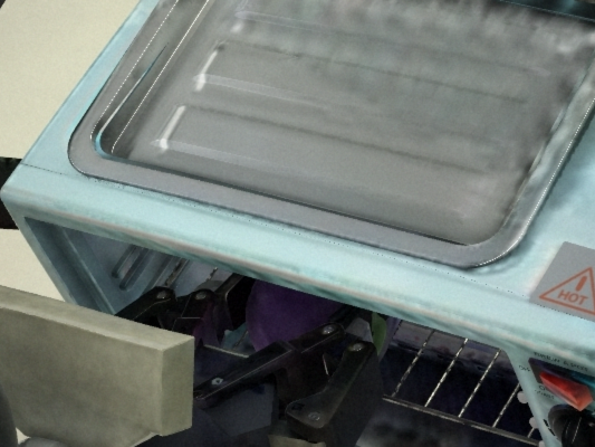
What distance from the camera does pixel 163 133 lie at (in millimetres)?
1137

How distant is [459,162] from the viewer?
106.9 centimetres

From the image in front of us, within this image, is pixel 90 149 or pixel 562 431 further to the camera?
pixel 90 149

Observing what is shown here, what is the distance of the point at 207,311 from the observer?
1.109 meters

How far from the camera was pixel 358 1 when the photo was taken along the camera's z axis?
1.143 m

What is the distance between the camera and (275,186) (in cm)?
109.6

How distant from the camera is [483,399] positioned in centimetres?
117.6

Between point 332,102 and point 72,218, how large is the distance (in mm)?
126

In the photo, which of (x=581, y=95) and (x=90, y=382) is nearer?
(x=90, y=382)

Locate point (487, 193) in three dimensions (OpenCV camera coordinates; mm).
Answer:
(79, -12, 1055)

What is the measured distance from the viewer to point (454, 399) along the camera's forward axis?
118.2cm

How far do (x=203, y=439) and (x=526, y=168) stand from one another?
176mm

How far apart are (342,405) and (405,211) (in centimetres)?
8.7

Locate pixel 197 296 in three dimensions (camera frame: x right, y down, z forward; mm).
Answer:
(-44, 32, 1119)

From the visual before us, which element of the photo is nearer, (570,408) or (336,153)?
(570,408)

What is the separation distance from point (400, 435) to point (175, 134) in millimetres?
177

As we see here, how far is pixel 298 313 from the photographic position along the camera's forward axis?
43.64 inches
